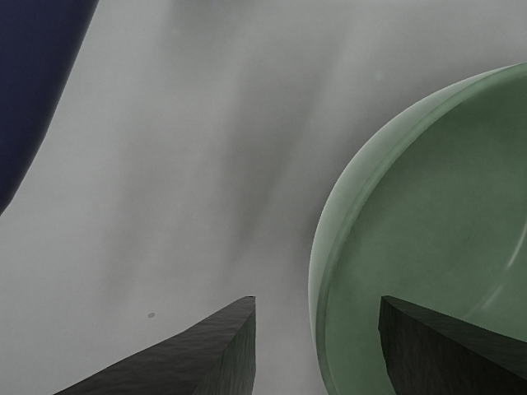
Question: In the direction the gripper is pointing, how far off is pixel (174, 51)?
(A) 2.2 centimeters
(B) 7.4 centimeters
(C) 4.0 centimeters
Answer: C

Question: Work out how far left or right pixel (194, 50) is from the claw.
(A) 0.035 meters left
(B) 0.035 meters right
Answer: A

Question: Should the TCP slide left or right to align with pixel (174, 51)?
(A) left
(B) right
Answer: A

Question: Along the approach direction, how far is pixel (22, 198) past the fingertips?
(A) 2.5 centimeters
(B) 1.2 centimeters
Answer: A

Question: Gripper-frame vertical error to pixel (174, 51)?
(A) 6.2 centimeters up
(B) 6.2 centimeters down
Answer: A

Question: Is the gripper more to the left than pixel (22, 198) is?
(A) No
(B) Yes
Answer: A

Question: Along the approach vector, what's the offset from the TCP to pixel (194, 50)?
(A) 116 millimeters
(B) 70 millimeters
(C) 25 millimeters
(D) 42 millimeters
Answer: D

